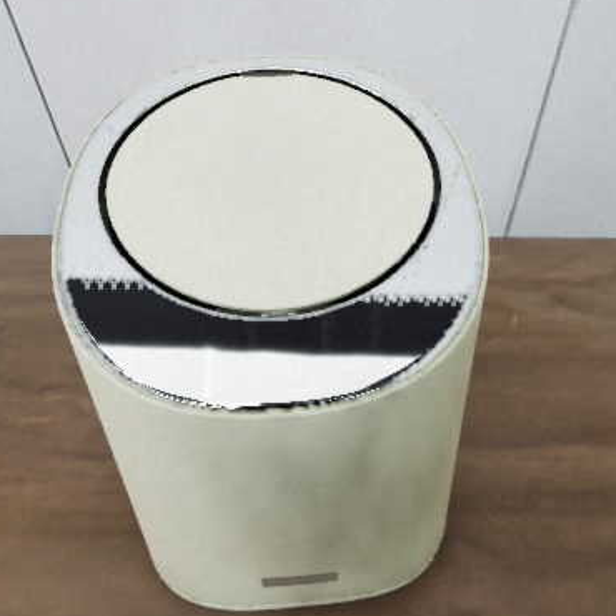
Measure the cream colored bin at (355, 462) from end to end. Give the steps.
Physical span ~ 19.9 cm
Edge pixels: (270, 54), (270, 603)
Apparent span = 603 - 54 = 549 px
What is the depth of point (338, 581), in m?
0.181
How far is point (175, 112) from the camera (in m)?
0.165
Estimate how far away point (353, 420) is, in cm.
12.0
